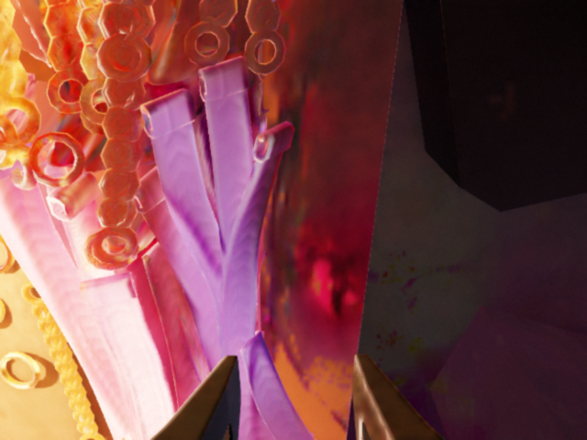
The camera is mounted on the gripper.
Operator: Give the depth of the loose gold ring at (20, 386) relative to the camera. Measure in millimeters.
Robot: approximately 285 millimeters
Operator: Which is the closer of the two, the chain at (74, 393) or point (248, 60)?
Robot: point (248, 60)
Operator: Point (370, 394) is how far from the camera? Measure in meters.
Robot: approximately 0.084 meters
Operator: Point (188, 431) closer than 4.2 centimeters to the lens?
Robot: no
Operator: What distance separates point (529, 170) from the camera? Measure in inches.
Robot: approximately 27.4 inches
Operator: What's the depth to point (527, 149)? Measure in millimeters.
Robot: approximately 683 millimeters
